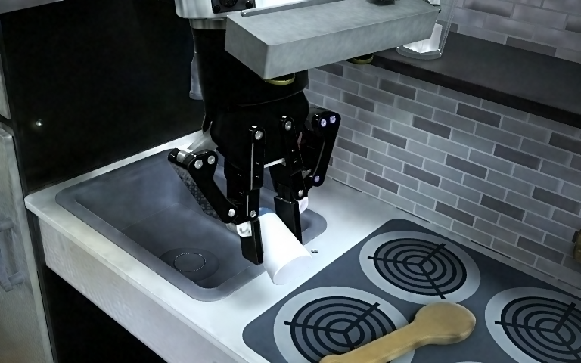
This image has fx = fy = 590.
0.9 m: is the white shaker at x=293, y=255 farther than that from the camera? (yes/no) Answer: No.
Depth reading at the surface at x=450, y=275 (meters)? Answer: 0.566 m.
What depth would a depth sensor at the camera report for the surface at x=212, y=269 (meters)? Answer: 0.656 m.
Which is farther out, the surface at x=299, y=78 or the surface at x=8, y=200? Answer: The surface at x=8, y=200.
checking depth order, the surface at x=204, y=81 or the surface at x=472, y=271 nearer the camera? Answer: The surface at x=204, y=81.
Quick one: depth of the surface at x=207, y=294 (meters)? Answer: 0.517 m.
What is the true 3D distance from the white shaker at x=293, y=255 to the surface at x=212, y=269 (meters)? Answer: 0.251 m.
